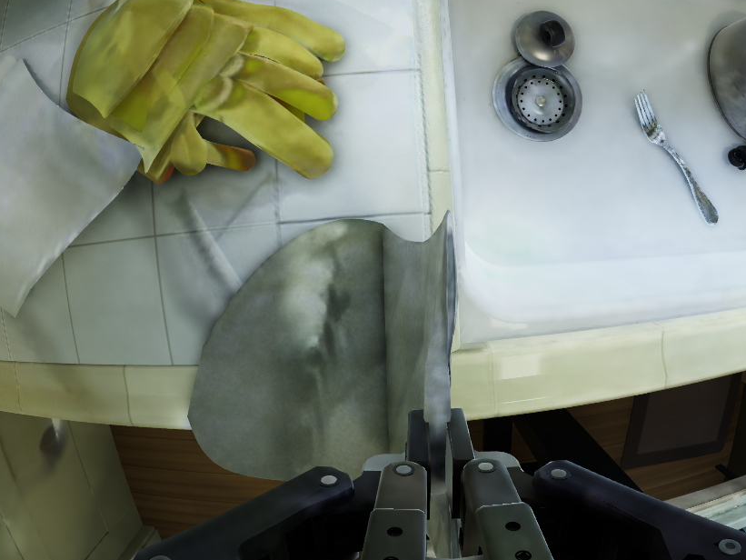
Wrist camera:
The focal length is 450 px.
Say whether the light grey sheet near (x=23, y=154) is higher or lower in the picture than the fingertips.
higher
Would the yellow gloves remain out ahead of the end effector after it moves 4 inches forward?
yes
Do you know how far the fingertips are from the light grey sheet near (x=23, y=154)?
16.1 inches
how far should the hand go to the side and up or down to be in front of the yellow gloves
left 6.0 inches, up 7.3 inches
